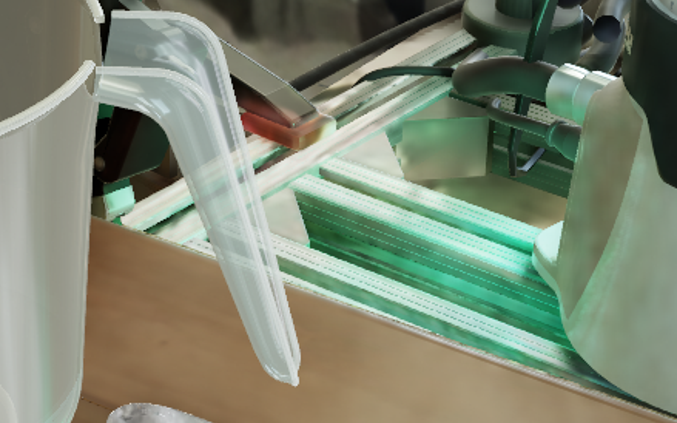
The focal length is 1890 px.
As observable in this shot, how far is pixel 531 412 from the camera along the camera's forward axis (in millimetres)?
533

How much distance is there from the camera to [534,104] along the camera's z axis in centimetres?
91.2

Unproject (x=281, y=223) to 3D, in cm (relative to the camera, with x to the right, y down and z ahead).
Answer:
(-2.4, 0.5, 81.0)

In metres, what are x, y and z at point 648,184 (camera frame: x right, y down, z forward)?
(0.110, -0.010, 0.668)

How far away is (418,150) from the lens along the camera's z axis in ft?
2.973

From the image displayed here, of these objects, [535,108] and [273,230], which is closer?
[273,230]

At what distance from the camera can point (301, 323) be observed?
0.570 meters

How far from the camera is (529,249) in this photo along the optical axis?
0.799 metres

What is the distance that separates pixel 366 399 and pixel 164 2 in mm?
1495

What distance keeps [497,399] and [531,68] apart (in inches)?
12.36

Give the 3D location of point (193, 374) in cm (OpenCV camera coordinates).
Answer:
(-4.2, 4.7, 54.6)

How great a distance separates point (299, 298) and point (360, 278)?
0.189 m

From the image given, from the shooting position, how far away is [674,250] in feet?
2.177

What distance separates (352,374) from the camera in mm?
547

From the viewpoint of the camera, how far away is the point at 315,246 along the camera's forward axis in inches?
33.12

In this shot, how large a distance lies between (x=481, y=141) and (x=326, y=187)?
108 mm

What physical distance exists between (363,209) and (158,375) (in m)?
0.286

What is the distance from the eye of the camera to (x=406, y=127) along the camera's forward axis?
89.9 centimetres

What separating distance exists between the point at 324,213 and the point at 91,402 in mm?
308
